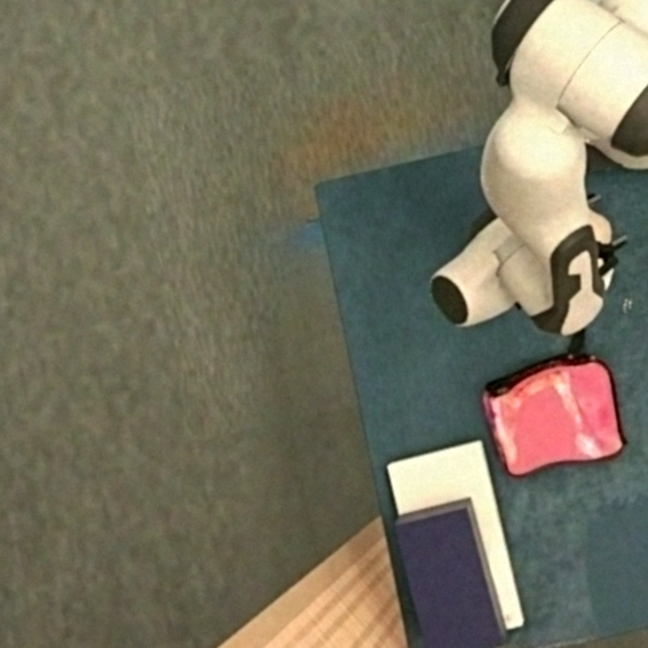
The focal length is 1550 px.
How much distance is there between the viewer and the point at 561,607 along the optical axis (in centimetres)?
220.8

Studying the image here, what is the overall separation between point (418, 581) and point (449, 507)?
0.112 m

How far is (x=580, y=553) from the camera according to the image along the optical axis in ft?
7.231

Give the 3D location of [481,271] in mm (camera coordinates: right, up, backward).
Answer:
(193, 64, -1892)

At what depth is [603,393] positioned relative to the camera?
217.5 cm

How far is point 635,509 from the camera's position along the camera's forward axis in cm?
219.1

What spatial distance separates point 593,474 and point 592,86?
0.838m

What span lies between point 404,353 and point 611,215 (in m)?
0.358

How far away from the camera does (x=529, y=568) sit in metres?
2.217

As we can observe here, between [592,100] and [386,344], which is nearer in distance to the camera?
[592,100]

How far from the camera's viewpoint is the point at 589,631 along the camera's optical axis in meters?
2.200

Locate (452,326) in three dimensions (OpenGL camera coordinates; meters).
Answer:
(0.186, -0.004, -2.244)

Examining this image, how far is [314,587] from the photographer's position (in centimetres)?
213.8

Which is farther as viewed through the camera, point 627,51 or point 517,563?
point 517,563

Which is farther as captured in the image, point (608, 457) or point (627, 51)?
point (608, 457)

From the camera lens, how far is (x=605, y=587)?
7.207 feet

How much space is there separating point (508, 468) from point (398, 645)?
1.047ft
